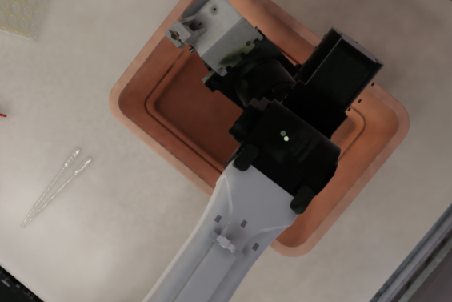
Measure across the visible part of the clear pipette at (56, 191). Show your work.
Real span ≈ 13.7 cm
Edge pixels: (28, 220), (91, 157)
Span in pixels = √((91 − 28)² + (220 − 157)²) = 89 px
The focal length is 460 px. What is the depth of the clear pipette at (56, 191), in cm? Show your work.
Distance from the camera = focal length × real span ÷ span in pixels = 460 × 13.7 ÷ 89 = 70.8 cm
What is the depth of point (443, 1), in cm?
64.0
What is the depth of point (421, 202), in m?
0.649
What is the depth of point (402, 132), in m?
0.506
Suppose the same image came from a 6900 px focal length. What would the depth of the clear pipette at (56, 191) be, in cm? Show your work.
Distance from the camera = focal length × real span ÷ span in pixels = 6900 × 13.7 ÷ 89 = 1062.1 cm
